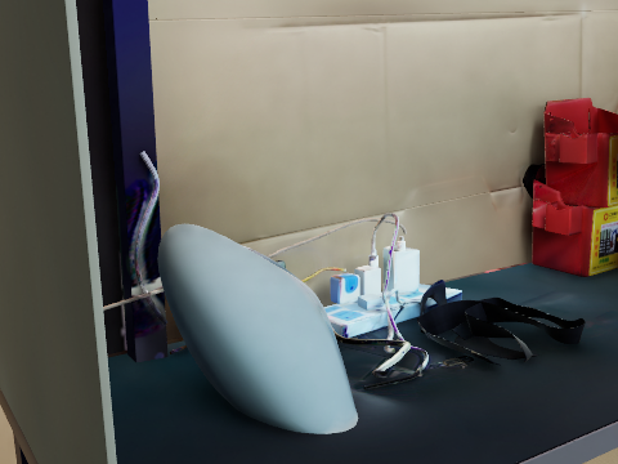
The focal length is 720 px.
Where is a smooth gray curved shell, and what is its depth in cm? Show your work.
Position in the image: (237, 329)
Edge pixels: (205, 228), (307, 432)
Apparent span = sqrt((307 - 205)^2 + (432 - 228)^2) = 228 px
Physical span: about 23.9 cm
Distance from the camera = focal length * physical span / apparent span = 720 * 23.9 / 228 = 75.5 cm
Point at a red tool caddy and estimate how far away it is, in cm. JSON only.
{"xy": [580, 173], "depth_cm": 113.6}
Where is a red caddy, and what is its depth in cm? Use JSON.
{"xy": [571, 231], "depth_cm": 113.4}
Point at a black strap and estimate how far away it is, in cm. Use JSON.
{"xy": [486, 317], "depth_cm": 93.9}
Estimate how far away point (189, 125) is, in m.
0.907
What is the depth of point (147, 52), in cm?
81.0
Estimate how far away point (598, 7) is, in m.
1.244
